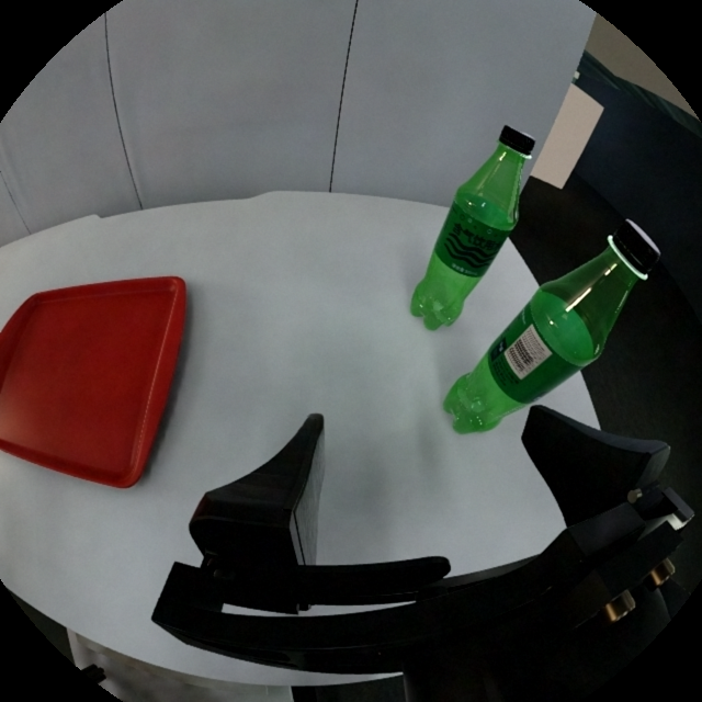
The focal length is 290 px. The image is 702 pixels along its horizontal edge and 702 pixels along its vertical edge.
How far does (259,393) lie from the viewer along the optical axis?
10.70 inches

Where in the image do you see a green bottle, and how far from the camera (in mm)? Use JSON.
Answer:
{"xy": [578, 314], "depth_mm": 128}

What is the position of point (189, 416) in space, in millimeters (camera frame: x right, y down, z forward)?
(-158, 64, 247)

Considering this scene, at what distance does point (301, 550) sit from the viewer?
0.055 meters

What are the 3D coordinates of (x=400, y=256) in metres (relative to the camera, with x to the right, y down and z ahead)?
(0.075, -0.142, 0.413)

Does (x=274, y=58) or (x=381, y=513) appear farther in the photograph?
(x=274, y=58)

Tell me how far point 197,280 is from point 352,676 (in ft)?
1.559

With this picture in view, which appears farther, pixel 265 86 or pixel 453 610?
pixel 265 86

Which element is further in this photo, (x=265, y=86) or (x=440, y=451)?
(x=265, y=86)

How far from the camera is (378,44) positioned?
25.5 cm

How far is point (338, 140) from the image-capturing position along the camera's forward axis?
405 millimetres

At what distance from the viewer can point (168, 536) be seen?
0.600ft

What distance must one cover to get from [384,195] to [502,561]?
1.982 feet

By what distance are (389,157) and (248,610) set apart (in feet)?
2.137

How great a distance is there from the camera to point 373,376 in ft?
0.981

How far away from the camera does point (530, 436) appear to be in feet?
0.386

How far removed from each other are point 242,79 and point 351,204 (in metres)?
0.301

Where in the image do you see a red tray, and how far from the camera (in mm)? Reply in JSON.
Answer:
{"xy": [113, 400], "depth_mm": 233}

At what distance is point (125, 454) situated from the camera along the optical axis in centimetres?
20.9
